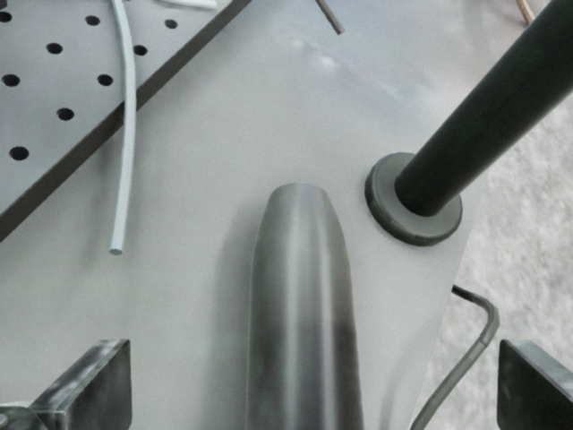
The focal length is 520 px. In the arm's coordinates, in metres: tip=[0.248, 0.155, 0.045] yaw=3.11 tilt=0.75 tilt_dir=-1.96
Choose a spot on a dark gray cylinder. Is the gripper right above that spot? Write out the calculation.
Dark gray cylinder: at (305, 274)
Spot straight below the gripper: (274, 390)
Error right in the picture: about 0.009 m
Error up in the picture: about 0.038 m
Picture right, in the arm's axes = (cos(yaw), sin(yaw)) = (cos(3.11), sin(3.11)) = (-1.000, 0.032)
Picture up, in the arm's axes = (-sin(yaw), cos(yaw)) = (-0.032, -1.000)
Move = error right * picture right + error up * picture up = 0.009 * (-1.000, 0.032) + 0.038 * (-0.032, -1.000) = (-0.010, -0.038) m
Goal = tip + move = (0.248, 0.155) + (-0.010, -0.038) = (0.238, 0.117) m
Length of the move = sqrt((-0.010)^2 + (-0.038)^2) = 0.039 m
Lined up (within 0.02 m)? 0.039 >= 0.02, so no
